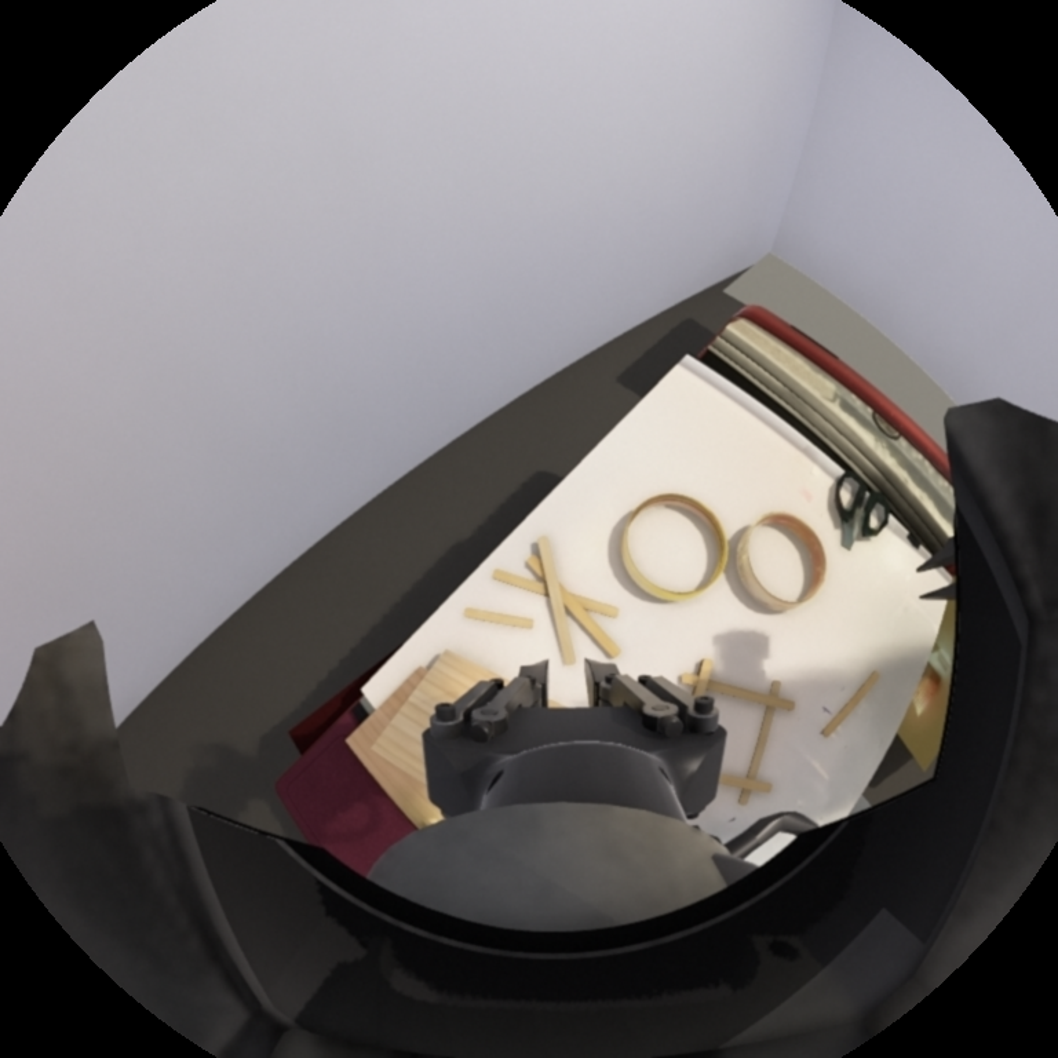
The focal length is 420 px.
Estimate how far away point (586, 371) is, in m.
1.38
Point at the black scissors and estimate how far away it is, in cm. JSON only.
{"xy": [847, 524], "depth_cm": 36.0}
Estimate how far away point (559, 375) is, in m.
1.37
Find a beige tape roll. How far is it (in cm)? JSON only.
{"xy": [816, 547], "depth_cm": 34.1}
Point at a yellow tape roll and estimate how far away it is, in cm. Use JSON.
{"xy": [718, 532], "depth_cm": 35.8}
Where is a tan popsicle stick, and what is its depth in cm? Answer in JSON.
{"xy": [555, 593], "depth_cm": 34.9}
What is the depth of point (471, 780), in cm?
9.7
